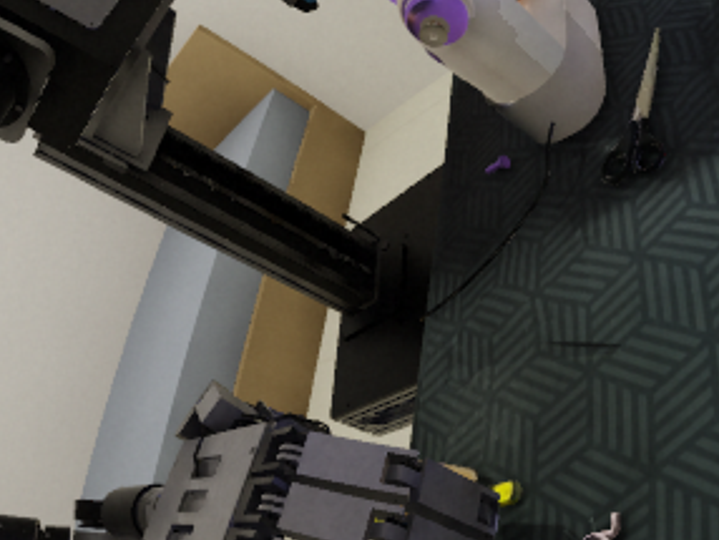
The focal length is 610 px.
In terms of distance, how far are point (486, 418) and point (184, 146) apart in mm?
839

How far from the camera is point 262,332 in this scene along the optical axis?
2.048m

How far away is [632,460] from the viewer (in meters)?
0.304

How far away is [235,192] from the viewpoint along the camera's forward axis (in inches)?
44.69

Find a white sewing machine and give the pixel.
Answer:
(541, 71)

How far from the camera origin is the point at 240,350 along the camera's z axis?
6.536 feet

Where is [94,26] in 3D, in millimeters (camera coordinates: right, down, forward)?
(-340, -315, 687)

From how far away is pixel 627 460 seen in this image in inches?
12.08

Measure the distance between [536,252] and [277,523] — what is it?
274 millimetres

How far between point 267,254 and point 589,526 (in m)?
0.874

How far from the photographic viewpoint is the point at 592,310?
1.240 feet

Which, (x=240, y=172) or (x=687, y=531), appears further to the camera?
(x=240, y=172)

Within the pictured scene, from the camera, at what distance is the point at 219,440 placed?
373 millimetres

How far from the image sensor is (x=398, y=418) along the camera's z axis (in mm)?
1207

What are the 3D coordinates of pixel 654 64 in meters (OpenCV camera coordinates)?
(0.228, -0.165, 0.418)

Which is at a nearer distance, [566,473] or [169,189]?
[566,473]

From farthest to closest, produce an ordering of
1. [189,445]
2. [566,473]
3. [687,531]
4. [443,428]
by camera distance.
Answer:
[443,428] > [189,445] > [566,473] > [687,531]

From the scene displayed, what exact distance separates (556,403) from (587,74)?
258mm
